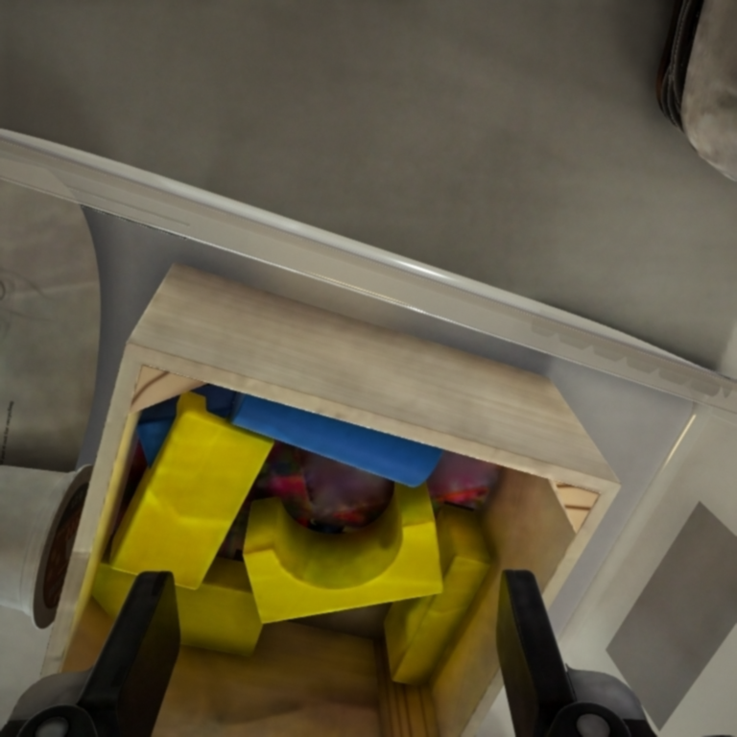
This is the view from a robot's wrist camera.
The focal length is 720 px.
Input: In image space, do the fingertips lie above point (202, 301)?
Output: No
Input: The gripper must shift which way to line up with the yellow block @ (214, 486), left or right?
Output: Left
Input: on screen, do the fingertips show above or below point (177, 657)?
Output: Above
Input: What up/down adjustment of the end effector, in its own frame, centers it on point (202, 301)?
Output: Up by 50 millimetres
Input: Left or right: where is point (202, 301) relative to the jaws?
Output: Left
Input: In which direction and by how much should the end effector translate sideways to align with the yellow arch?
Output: Left by 6 millimetres
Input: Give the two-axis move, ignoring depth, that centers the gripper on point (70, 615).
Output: Left by 74 millimetres and down by 26 millimetres
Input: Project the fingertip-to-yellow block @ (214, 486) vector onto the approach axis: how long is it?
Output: 53 millimetres
